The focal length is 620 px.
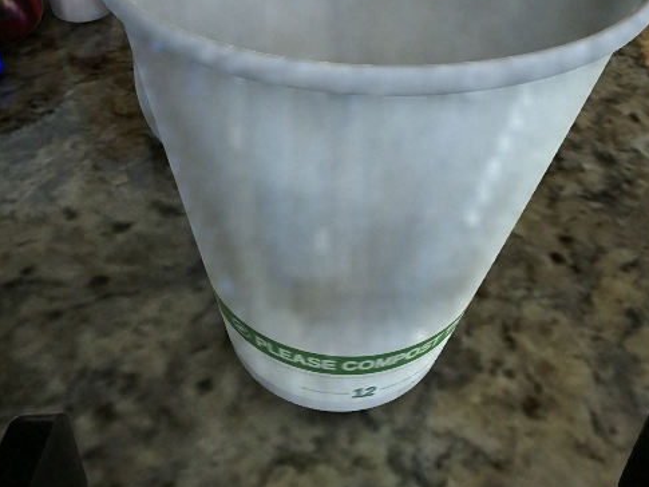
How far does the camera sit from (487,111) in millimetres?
80

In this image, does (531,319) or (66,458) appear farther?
(531,319)

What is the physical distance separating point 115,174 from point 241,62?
0.157 metres

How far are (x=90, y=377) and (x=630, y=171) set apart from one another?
19.2 cm

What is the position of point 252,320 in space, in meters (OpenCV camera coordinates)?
(-0.016, 0.016, 0.133)

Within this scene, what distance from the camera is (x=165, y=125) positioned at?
101mm

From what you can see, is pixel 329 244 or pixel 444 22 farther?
pixel 444 22

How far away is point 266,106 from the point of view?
0.080 meters

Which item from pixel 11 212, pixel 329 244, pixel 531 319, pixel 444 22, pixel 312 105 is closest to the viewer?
pixel 312 105

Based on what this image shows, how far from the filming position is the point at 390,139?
81 millimetres

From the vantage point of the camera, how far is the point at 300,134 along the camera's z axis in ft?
0.268

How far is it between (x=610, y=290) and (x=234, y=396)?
11.5 cm

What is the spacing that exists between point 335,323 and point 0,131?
6.87 inches

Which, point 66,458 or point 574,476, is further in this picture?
point 574,476

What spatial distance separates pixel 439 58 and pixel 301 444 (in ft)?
0.329

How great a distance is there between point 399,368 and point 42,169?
0.487ft

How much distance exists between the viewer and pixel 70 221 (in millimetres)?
200

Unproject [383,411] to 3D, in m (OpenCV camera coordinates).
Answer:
(0.015, 0.043, 0.161)

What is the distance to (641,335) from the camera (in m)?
0.180

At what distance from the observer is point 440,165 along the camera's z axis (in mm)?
86

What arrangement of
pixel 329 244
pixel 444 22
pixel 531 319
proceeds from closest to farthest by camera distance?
pixel 329 244
pixel 444 22
pixel 531 319

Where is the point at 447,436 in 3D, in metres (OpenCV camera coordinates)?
(0.031, 0.048, 0.157)

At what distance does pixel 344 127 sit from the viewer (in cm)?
7.9
